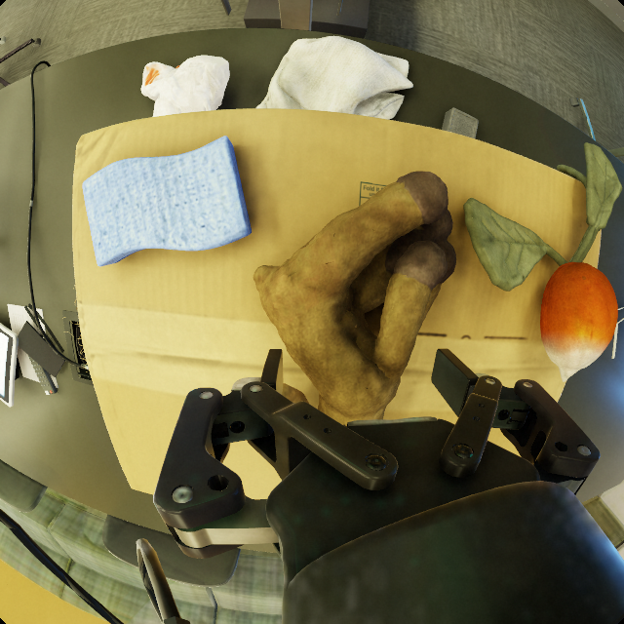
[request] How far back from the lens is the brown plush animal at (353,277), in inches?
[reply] About 6 in from the camera.
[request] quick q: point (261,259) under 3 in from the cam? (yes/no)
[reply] No
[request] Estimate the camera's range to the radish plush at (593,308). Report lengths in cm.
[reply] About 14 cm from the camera.
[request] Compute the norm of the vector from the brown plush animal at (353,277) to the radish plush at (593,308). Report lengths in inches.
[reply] About 7 in, straight-line.
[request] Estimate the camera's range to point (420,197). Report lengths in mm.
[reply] Around 133 mm.
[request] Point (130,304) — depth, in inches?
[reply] Looks like 8 in.
